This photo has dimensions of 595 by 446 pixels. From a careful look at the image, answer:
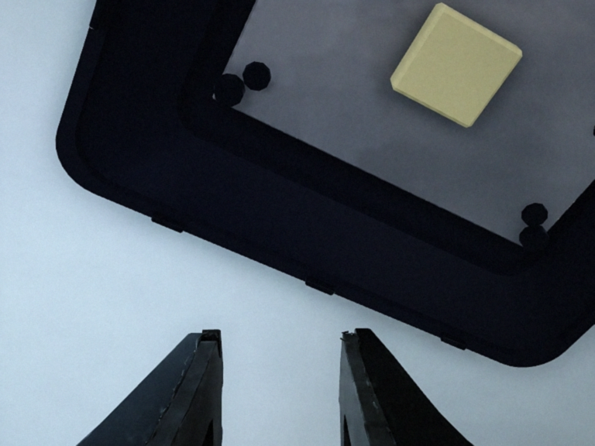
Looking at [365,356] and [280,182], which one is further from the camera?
[280,182]

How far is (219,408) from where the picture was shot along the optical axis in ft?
0.31

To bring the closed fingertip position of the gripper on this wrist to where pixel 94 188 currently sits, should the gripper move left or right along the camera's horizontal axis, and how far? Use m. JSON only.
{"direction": "left", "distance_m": 0.033}

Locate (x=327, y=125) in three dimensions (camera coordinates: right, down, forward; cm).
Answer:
(0.5, -1.6, 9.9)

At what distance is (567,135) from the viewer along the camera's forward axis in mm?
99

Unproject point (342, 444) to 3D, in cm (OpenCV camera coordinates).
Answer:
(0.7, 3.4, 9.0)

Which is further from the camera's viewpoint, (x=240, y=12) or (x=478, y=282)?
(x=478, y=282)

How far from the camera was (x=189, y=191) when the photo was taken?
4.17 inches

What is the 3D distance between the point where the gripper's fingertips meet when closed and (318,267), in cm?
2.2

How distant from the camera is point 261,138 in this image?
10.6cm

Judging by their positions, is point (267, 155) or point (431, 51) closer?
point (431, 51)

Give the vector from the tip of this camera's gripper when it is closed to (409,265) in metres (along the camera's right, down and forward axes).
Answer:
(0.025, -0.014, 0.018)

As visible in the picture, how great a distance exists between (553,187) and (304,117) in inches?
1.83

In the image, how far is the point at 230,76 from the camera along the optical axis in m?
0.09

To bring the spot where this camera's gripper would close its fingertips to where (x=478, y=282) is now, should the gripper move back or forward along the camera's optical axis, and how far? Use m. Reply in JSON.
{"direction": "forward", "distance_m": 0.022}

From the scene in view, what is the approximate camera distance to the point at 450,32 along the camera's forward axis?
3.39 inches

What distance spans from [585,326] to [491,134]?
0.05 m

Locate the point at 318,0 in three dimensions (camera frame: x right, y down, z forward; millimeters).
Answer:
(3, -33, 88)

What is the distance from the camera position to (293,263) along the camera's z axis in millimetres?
111

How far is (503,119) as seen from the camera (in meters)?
0.10

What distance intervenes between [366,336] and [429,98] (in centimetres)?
3.8

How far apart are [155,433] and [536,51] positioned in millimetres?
77

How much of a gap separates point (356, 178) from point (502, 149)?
26 mm

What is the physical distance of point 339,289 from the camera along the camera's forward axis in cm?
11.4
